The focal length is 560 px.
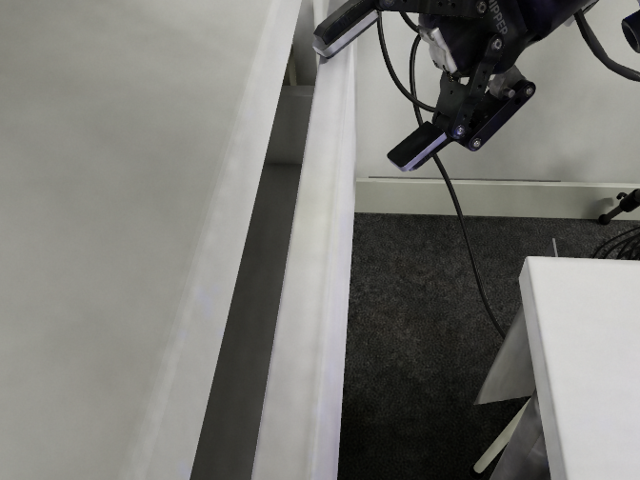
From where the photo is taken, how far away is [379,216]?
1404 millimetres

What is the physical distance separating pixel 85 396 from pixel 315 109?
0.20 metres

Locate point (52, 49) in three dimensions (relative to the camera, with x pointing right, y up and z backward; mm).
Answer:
(-108, 77, -229)

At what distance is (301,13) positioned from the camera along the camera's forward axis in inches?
16.31

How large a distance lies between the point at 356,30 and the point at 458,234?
109.1 cm

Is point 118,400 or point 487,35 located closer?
point 118,400

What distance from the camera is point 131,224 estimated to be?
0.16 meters

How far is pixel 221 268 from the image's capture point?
0.17 meters

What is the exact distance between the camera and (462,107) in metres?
0.36

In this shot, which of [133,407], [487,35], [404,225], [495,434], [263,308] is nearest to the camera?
[133,407]

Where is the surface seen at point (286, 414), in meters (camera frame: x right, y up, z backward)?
(-0.011, -0.056, -0.181)

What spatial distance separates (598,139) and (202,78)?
1.20m

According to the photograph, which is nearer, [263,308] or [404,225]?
[263,308]

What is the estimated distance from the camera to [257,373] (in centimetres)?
34.0

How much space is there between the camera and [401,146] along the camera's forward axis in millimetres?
379

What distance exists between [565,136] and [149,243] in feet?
4.01

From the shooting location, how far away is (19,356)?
13.3cm

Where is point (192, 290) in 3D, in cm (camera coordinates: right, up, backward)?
(-3.3, -1.3, -14.6)

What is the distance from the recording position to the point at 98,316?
0.14 meters

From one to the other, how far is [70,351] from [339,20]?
24.0 cm

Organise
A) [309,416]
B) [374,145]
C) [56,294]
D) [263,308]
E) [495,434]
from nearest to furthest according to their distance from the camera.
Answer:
[56,294]
[309,416]
[263,308]
[495,434]
[374,145]

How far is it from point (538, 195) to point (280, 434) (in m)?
1.27

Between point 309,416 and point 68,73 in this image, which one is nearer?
point 309,416
